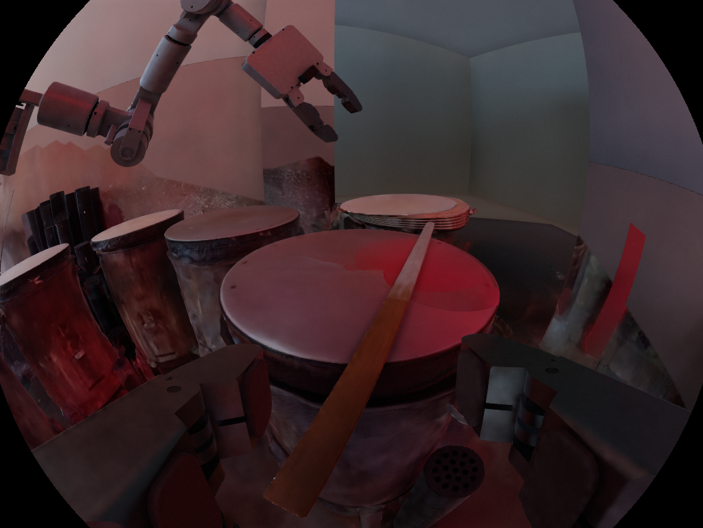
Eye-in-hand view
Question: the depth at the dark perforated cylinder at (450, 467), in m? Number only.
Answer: 0.296

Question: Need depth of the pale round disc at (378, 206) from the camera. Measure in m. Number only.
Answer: 0.770

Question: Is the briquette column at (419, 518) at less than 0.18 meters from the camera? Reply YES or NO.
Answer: NO

